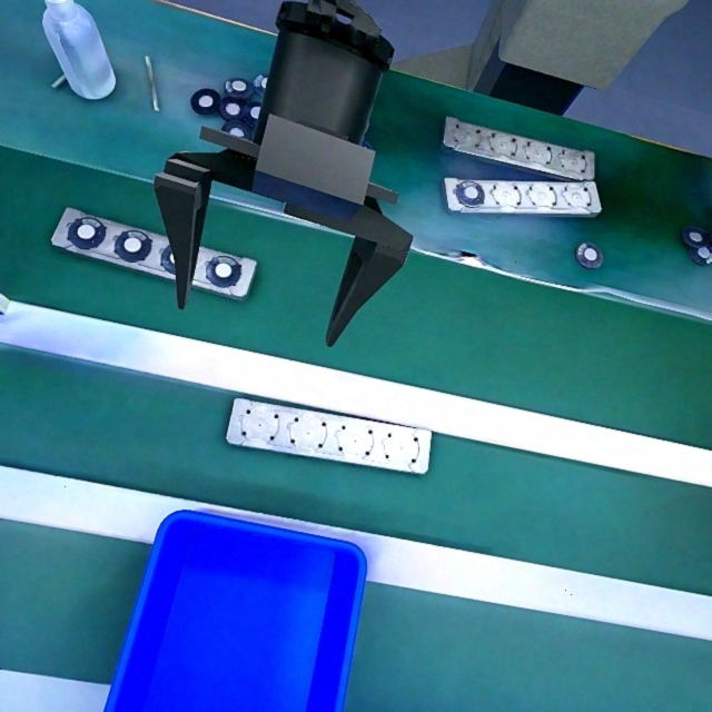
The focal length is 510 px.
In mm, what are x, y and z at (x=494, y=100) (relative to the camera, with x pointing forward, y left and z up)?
(707, -193, 356)

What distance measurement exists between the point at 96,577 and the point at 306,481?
212 mm

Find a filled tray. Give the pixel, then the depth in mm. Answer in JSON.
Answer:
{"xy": [60, 243], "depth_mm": 540}

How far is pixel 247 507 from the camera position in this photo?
509mm

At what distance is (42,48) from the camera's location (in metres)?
0.615

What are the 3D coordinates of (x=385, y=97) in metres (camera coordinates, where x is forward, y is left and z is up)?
(0.678, -0.039, 0.346)

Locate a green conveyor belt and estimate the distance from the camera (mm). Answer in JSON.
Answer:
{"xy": [564, 523], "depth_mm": 557}

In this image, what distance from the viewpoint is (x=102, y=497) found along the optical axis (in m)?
0.488

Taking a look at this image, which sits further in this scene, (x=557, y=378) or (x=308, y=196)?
(x=557, y=378)

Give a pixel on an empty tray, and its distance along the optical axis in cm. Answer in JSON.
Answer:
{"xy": [516, 146], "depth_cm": 67.5}

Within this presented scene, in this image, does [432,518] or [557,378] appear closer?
[432,518]

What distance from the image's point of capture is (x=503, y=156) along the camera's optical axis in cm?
67.2

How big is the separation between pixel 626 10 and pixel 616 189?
209mm

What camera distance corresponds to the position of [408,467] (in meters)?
0.537

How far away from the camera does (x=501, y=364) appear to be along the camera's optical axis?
598 millimetres

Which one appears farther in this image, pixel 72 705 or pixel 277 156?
pixel 72 705

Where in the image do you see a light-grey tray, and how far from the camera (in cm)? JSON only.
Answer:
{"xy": [266, 421], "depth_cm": 52.5}

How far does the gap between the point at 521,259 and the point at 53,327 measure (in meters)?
0.542

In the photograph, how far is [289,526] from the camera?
50.8cm

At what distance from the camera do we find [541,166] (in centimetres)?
67.7

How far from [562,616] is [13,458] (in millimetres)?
572
